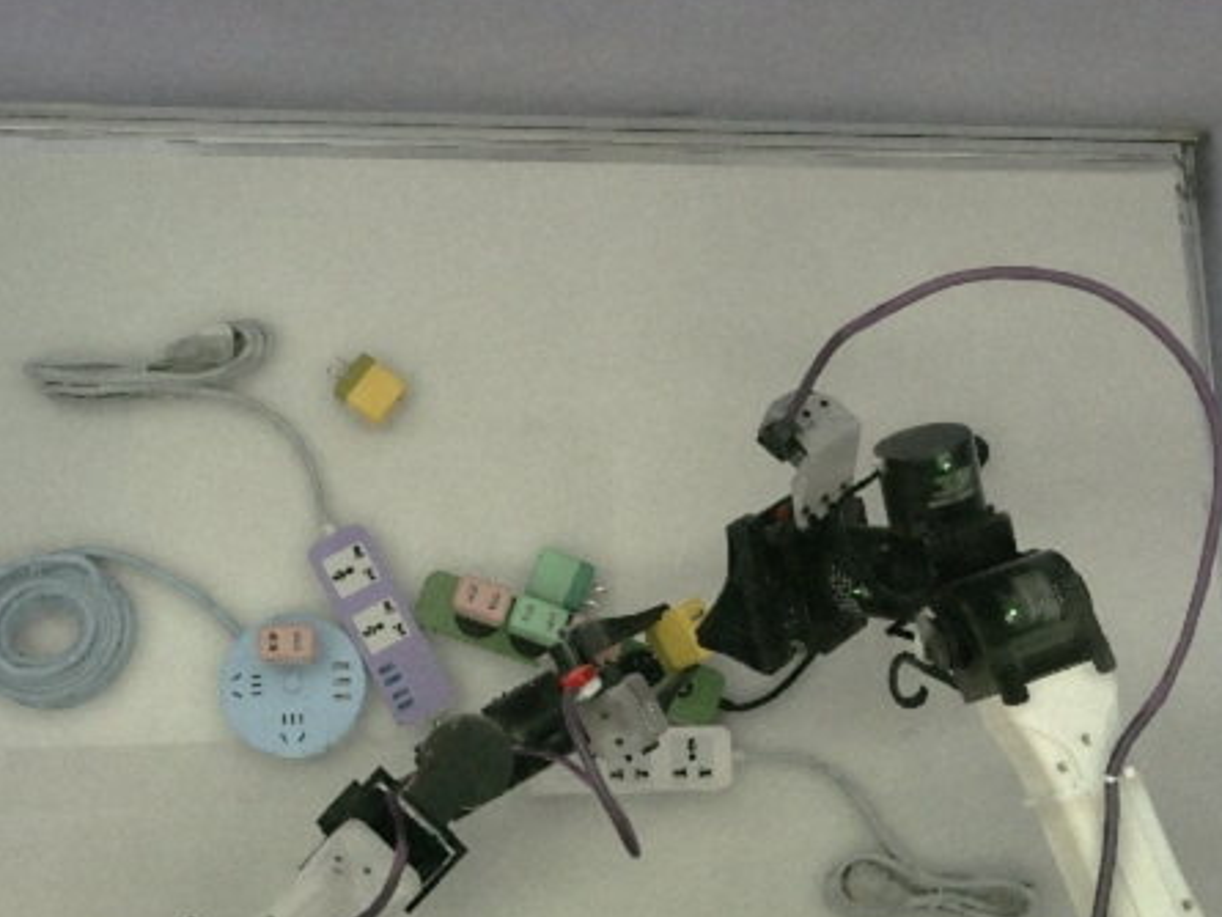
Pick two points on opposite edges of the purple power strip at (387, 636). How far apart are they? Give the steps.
Real size ≈ 17.4 cm
Edges: (326, 524), (430, 716)
Size in pixels = sqrt((430 - 326)^2 + (716 - 524)^2) = 218 px
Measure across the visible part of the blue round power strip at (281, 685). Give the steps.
Real size ≈ 11.0 cm
Edges: (220, 685), (367, 685)
Size in pixels = 367 - 220 = 147 px
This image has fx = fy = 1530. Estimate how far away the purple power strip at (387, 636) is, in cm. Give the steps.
Depth = focal length * real size / size in pixels = 1530 * 17.4 / 218 = 122.1 cm
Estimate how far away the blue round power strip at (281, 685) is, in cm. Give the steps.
Depth = focal length * real size / size in pixels = 1530 * 11.0 / 147 = 114.5 cm
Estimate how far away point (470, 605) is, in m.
1.15
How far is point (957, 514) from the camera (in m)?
0.85
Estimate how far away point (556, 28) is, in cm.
118.4
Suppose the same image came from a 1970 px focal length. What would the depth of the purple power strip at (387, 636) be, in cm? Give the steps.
Depth = focal length * real size / size in pixels = 1970 * 17.4 / 218 = 157.2 cm
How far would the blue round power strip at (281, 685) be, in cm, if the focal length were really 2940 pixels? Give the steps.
Depth = focal length * real size / size in pixels = 2940 * 11.0 / 147 = 220.0 cm
